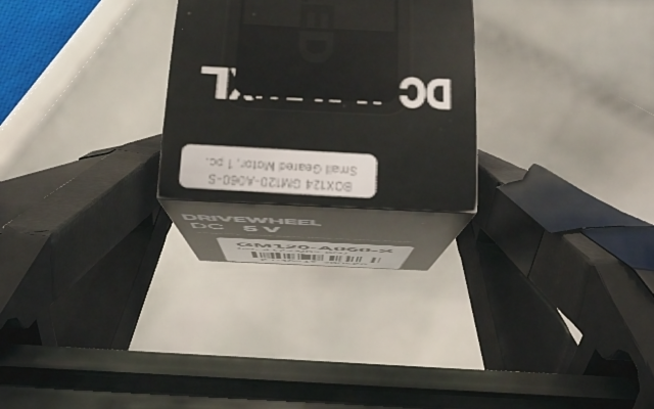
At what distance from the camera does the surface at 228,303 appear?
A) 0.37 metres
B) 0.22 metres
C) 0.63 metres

B

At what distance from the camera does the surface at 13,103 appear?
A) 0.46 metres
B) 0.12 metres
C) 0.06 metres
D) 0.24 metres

D

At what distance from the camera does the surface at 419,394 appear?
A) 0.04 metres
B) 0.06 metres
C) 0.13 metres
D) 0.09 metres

D

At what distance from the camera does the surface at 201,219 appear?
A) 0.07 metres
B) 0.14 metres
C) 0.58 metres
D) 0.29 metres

B

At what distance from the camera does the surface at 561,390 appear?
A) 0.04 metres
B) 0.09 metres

B

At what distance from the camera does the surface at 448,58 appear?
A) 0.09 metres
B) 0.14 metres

B

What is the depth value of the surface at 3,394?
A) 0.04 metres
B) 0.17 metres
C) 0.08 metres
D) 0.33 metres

C

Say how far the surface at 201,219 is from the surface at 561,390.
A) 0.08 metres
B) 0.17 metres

A

